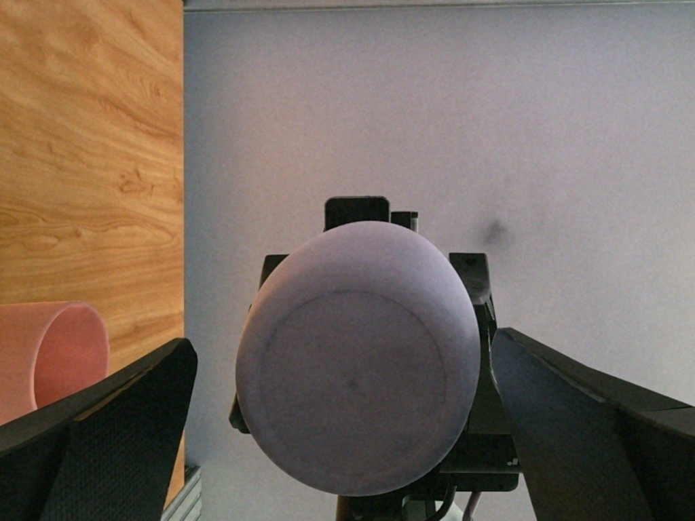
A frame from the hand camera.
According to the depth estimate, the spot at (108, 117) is 53.8 centimeters from the camera.
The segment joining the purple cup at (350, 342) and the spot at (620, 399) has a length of 5.2 centimeters.
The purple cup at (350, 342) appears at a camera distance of 11.2 centimeters.
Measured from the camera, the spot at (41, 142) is 43.3 centimeters away.
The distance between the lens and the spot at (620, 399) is 8.7 centimeters.
